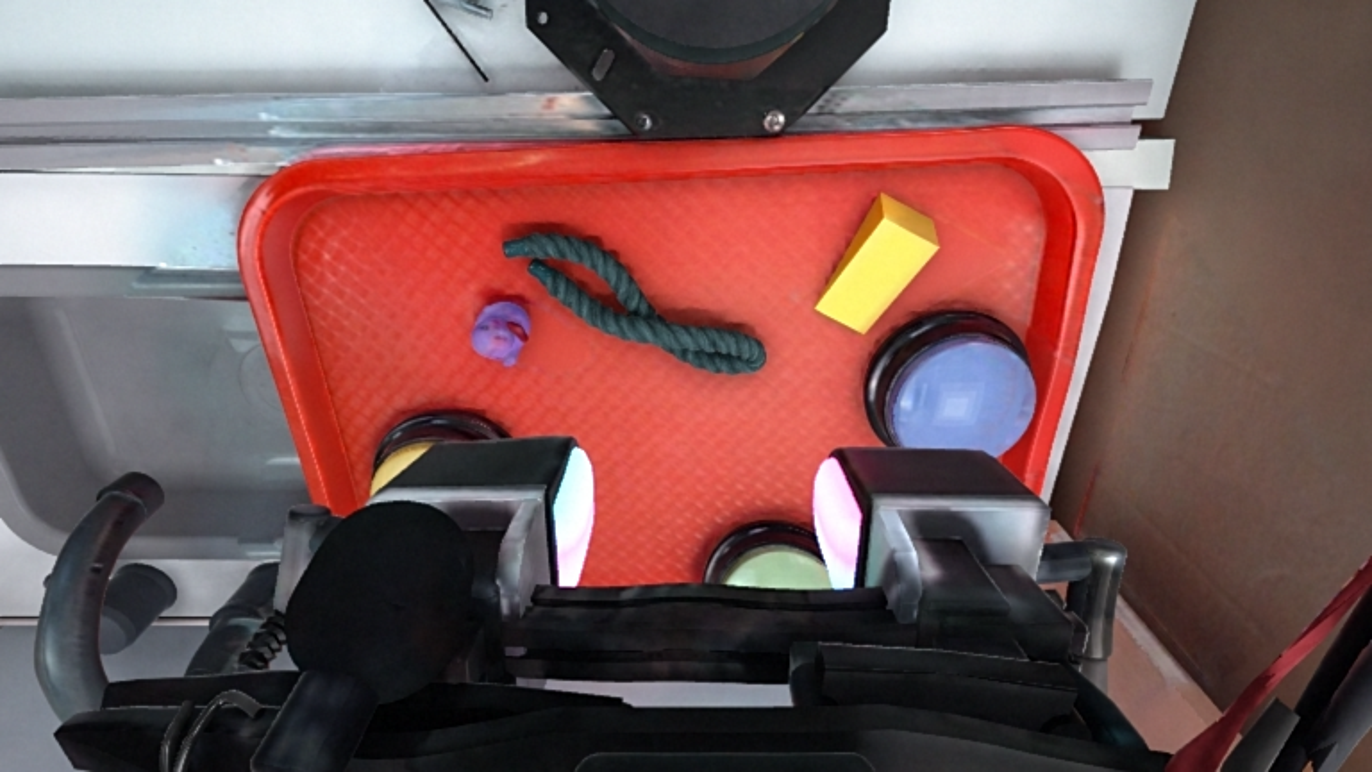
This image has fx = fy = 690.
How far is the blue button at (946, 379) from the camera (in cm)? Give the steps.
Real span ≈ 8.1 cm
Opposite edges: (866, 371), (1035, 388)
Span in the image = √((1035 - 866)² + (388 - 371)²) = 170 px
Distance = focal length · real span / span in the image = 690 · 8.1 / 170 = 32.9 cm
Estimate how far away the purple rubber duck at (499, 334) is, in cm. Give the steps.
Real span ≈ 3.1 cm
Opposite edges: (489, 358), (514, 304)
Span in the image = √((514 - 489)² + (358 - 304)²) = 60 px
Distance = focal length · real span / span in the image = 690 · 3.1 / 60 = 35.6 cm
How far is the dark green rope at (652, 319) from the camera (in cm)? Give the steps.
Real span ≈ 13.2 cm
Opposite edges: (515, 239), (743, 373)
Span in the image = √((743 - 515)² + (373 - 239)²) = 264 px
Distance = focal length · real span / span in the image = 690 · 13.2 / 264 = 34.5 cm
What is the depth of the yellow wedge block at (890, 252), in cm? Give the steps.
Real span ≈ 6.5 cm
Opposite edges: (848, 326), (914, 211)
Span in the image = √((914 - 848)² + (326 - 211)²) = 133 px
Distance = focal length · real span / span in the image = 690 · 6.5 / 133 = 33.7 cm
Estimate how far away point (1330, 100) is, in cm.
25.9
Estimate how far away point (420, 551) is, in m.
0.07
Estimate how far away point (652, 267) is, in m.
0.35
